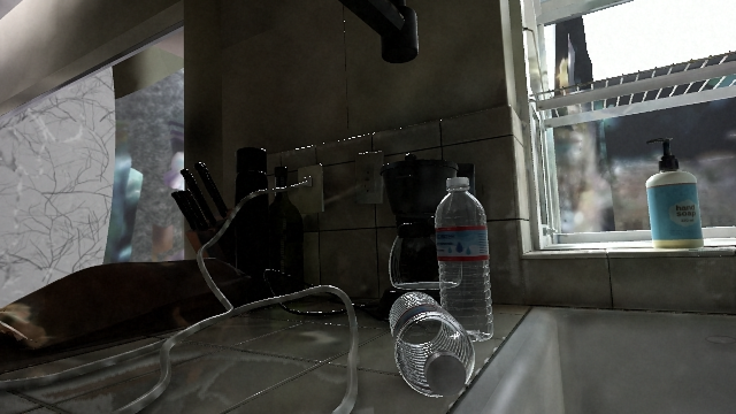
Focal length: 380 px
Nearer to camera: the clear water bottle at <457, 298>, or the blue hand soap bottle at <667, 232>? the clear water bottle
What's the distance to point <219, 121> from the camera position? 114.9 centimeters
Quick one: depth of point <458, 362>? 25.9 centimeters
what is distance between the clear water bottle at <457, 298> and the blue hand soap bottle at <667, 232> 41.1 centimeters
